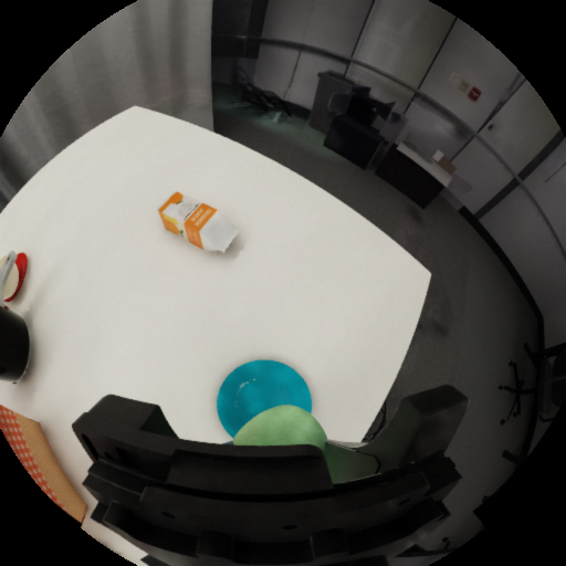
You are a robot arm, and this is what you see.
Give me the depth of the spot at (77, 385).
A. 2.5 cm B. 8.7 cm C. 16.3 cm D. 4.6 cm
C. 16.3 cm
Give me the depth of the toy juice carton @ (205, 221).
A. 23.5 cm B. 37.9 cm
A. 23.5 cm
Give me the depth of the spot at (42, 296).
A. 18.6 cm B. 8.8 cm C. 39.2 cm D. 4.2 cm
A. 18.6 cm
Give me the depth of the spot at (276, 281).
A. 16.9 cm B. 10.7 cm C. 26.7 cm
C. 26.7 cm
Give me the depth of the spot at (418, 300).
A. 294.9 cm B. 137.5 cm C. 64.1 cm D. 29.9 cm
D. 29.9 cm
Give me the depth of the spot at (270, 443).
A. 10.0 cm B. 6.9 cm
A. 10.0 cm
